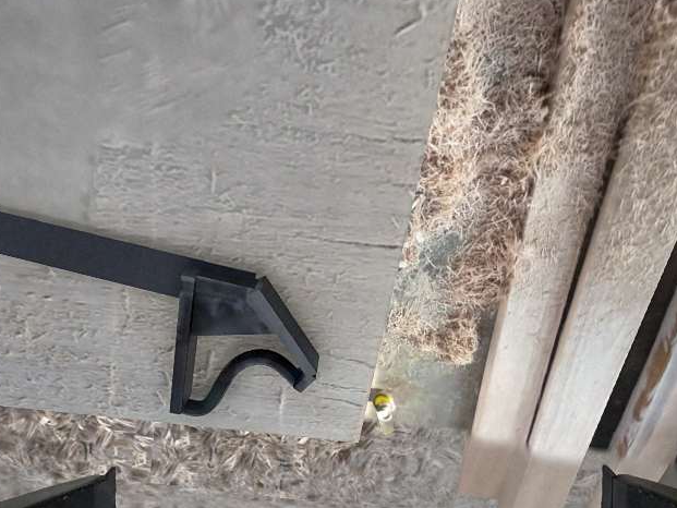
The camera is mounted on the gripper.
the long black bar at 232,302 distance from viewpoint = 23.2 cm.
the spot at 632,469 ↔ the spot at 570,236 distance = 81.8 cm.
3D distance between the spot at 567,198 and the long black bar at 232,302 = 89.6 cm.
